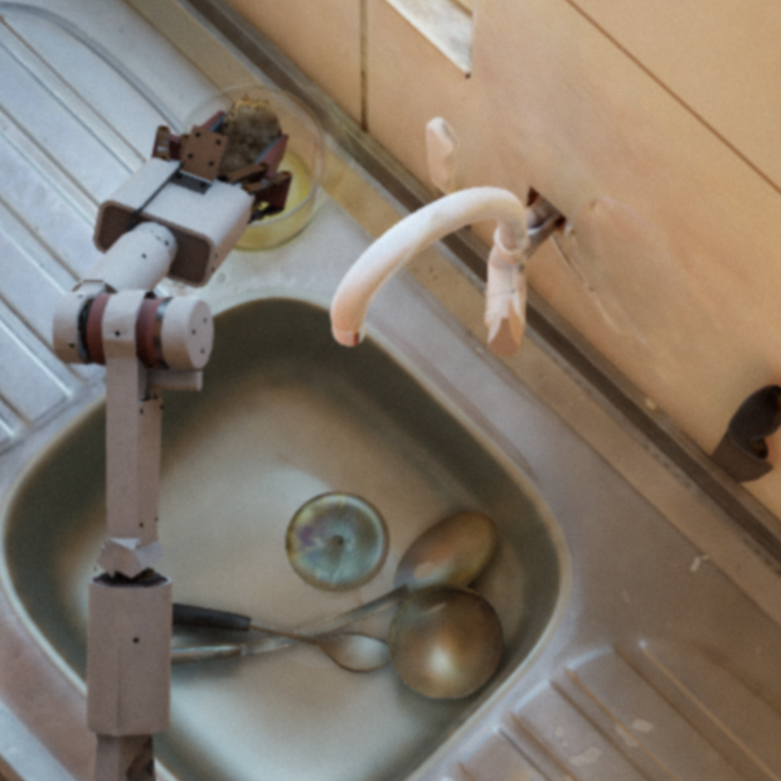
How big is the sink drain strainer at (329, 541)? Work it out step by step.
Actual span ≈ 8.6 cm
Edges: (285, 541), (389, 541)
Span in pixels = 389 - 285 = 104 px
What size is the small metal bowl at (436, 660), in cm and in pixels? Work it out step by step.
Actual span ≈ 9.2 cm
Edges: (404, 682), (486, 600)
Span in pixels = √((486 - 404)² + (682 - 600)²) = 116 px
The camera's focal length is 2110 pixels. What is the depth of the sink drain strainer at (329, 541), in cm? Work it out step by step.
Distance = focal length · actual span / span in pixels = 2110 · 8.6 / 104 = 174.5 cm
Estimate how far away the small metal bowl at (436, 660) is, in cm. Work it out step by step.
Distance = focal length · actual span / span in pixels = 2110 · 9.2 / 116 = 167.3 cm
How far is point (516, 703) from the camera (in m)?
1.585
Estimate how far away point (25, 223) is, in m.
1.698
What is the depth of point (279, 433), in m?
1.773
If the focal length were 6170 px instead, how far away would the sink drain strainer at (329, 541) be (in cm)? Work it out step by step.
Distance = focal length · actual span / span in pixels = 6170 · 8.6 / 104 = 510.2 cm
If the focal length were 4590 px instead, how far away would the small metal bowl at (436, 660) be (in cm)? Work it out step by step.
Distance = focal length · actual span / span in pixels = 4590 · 9.2 / 116 = 364.0 cm
